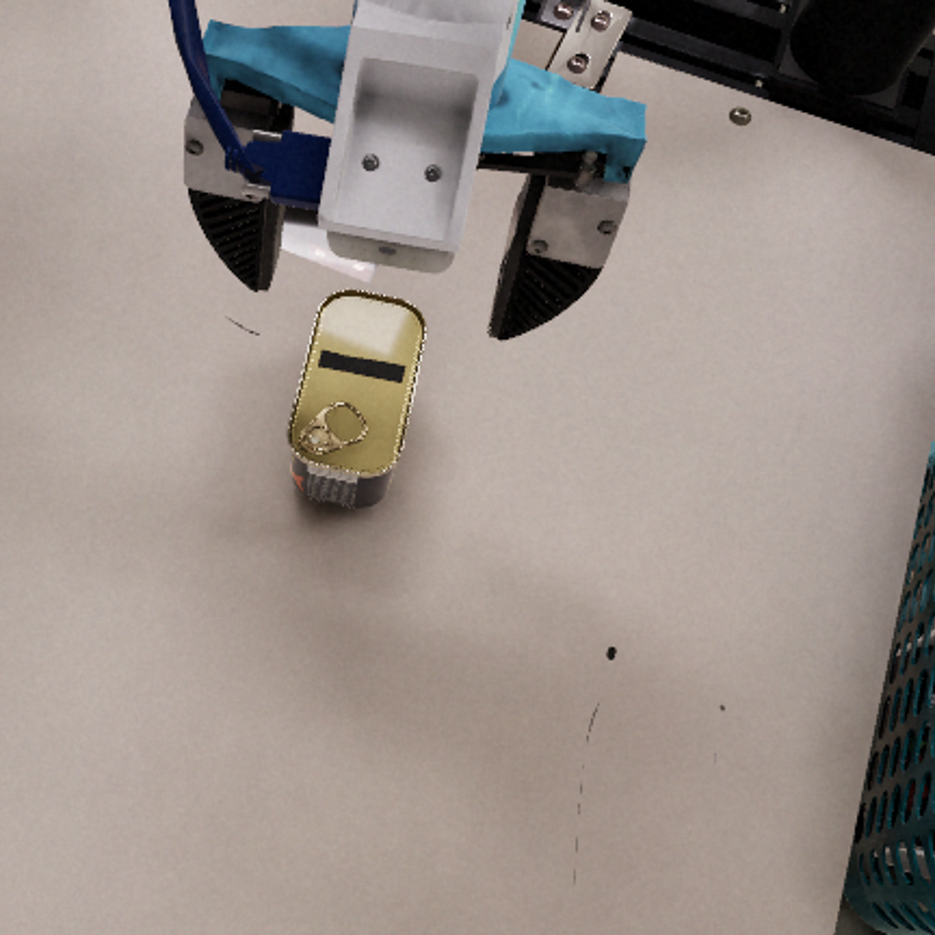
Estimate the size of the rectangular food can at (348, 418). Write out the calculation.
Actual size ~ 10.8 cm
Edge pixels: (332, 501), (375, 292)
Apparent size = sqrt((375 - 332)**2 + (501 - 292)**2) = 213 px
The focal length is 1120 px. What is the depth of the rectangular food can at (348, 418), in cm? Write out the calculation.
Depth = focal length * actual size / apparent size = 1120 * 10.8 / 213 = 56.8 cm
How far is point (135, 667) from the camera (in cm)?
53.1
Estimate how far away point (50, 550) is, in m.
0.553
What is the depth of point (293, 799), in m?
0.509
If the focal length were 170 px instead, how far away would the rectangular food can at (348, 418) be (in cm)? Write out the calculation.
Depth = focal length * actual size / apparent size = 170 * 10.8 / 213 = 8.6 cm
